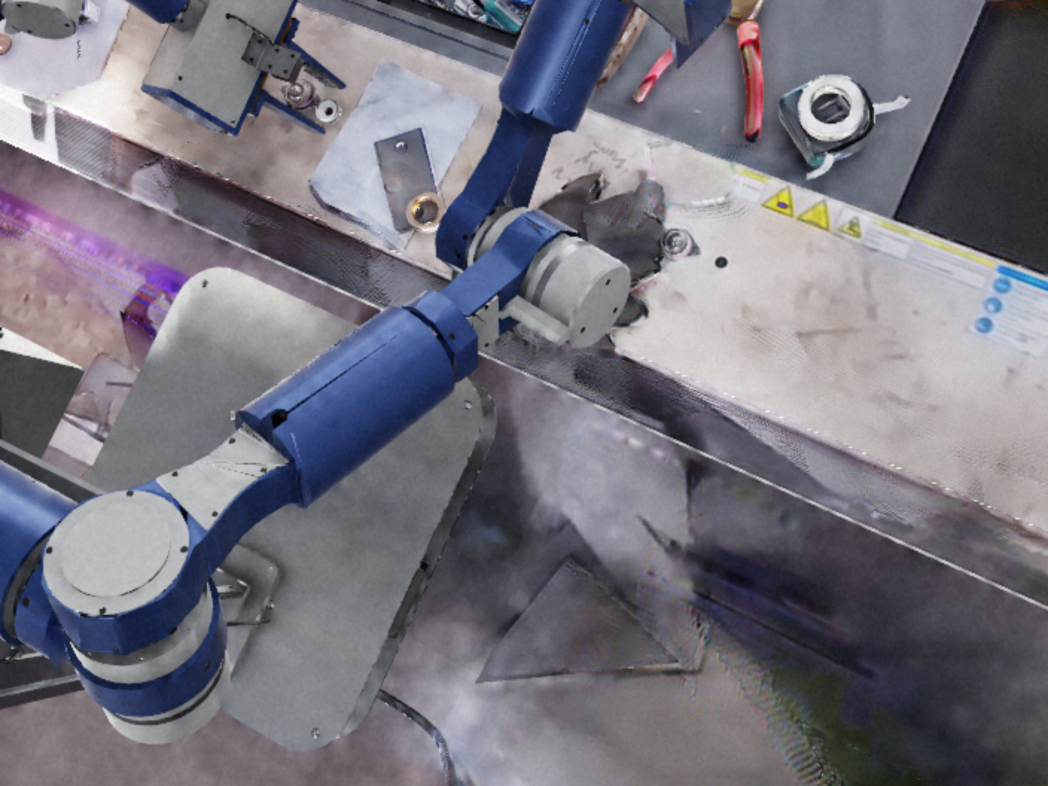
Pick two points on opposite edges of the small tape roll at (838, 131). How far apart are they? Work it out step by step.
Physical size ≈ 5.9 cm
Edge pixels: (830, 76), (830, 141)
Apparent size = 141 - 76 = 65 px
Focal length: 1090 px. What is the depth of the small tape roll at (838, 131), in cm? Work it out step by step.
Distance from the camera = focal length × physical size / apparent size = 1090 × 5.9 / 65 = 98.9 cm
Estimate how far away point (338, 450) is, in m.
0.598
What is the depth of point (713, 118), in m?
1.063
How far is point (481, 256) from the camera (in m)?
0.700
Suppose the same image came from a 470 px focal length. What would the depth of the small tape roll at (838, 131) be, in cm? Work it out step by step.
Distance from the camera = focal length × physical size / apparent size = 470 × 5.9 / 65 = 42.7 cm
